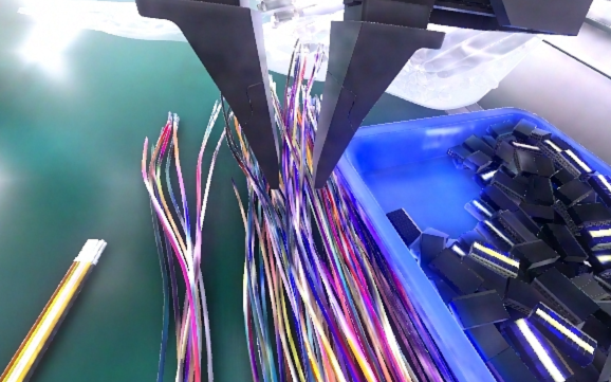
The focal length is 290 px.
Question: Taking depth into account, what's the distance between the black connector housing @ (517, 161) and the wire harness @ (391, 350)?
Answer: 6.4 in

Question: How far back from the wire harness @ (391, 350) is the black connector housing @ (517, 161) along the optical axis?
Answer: 3.3 in

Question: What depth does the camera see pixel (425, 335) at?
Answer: 4.3 in

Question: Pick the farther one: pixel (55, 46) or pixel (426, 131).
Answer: pixel (55, 46)

